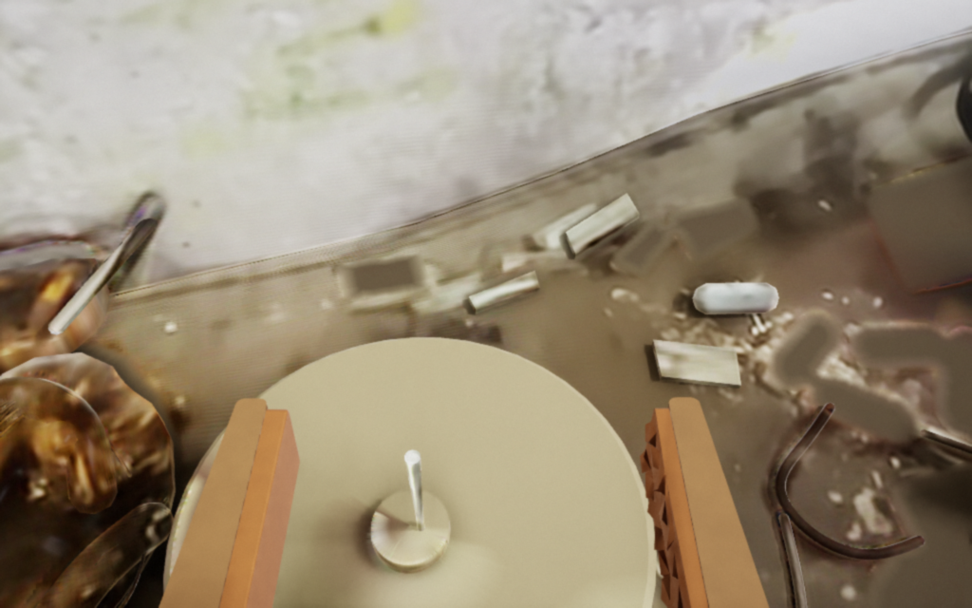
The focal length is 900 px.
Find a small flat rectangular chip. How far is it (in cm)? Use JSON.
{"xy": [700, 362], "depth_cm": 28.6}
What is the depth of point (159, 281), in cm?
32.6
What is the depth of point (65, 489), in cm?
23.4
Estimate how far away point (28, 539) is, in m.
0.233
